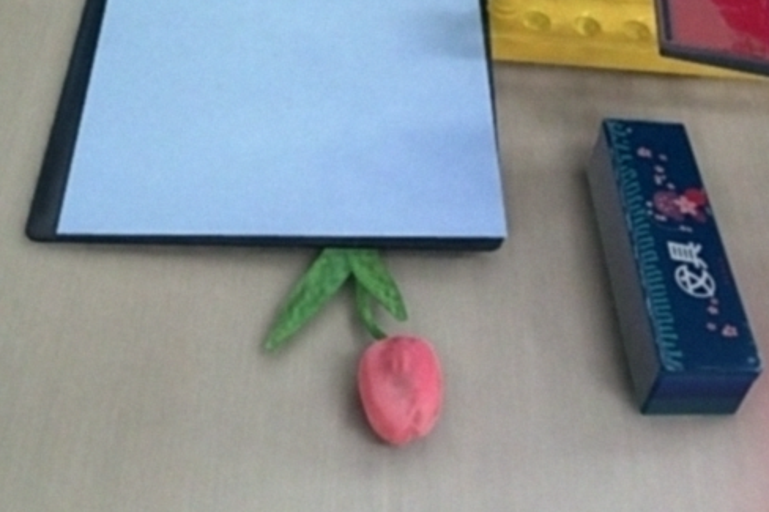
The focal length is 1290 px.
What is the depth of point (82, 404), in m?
0.539
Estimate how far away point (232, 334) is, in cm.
58.1
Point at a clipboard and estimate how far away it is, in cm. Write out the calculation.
Location: (194, 118)
Edge pixels: (72, 48), (491, 57)
Size in pixels = √((491 − 72)² + (57 − 48)²) = 419 px
Real size ≈ 22.2 cm
Distance from the camera = focal length × real size ÷ size in pixels = 1290 × 22.2 ÷ 419 = 68.3 cm
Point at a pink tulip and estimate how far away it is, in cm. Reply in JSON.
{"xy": [413, 393], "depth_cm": 54.5}
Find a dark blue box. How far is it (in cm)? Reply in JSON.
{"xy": [675, 315], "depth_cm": 60.0}
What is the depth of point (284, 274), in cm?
61.1
